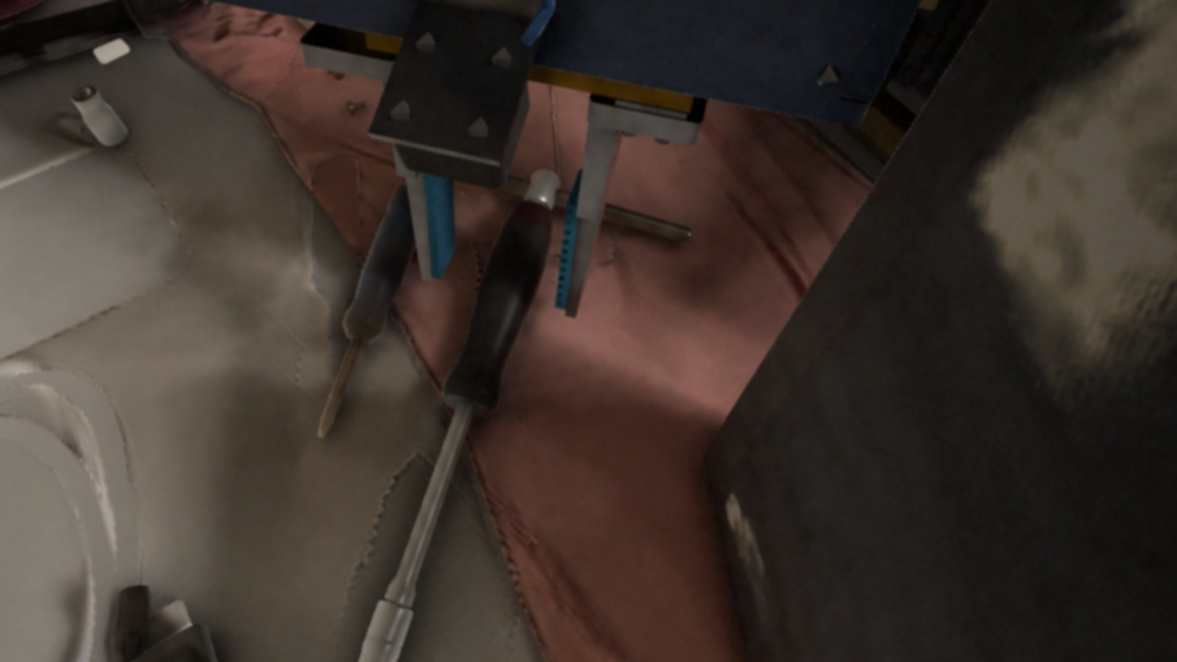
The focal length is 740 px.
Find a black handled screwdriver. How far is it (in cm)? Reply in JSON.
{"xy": [497, 329], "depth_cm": 24.3}
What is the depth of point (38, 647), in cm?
21.7
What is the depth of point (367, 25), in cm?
16.6
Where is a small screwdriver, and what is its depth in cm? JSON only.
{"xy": [379, 286], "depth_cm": 26.2}
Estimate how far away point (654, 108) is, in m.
0.16
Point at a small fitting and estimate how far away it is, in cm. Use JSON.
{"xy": [92, 107], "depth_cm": 30.0}
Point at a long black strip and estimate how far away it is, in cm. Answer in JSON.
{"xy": [18, 46], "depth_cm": 33.7}
